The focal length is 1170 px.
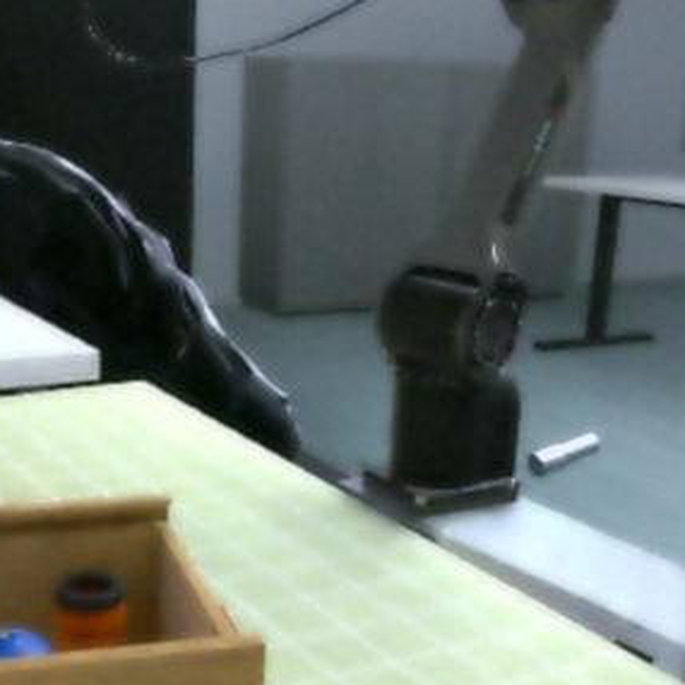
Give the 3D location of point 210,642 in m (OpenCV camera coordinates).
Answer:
(-0.045, 0.103, 0.392)

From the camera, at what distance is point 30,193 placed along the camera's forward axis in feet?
5.750

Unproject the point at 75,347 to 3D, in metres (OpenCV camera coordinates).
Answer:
(-0.314, 0.006, 1.361)

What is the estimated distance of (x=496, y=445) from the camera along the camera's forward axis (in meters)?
0.891

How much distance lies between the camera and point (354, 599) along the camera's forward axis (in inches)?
28.61

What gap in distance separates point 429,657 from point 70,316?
1239mm

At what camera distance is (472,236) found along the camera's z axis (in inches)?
34.00

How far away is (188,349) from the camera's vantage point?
1.868m

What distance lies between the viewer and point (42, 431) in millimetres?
1048

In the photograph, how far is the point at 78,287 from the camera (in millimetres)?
1784

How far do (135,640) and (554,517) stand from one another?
1.482ft

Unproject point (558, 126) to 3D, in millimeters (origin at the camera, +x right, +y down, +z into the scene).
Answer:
(156, -156, 888)

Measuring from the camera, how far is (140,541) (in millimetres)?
529

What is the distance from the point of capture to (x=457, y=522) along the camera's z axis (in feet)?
2.853
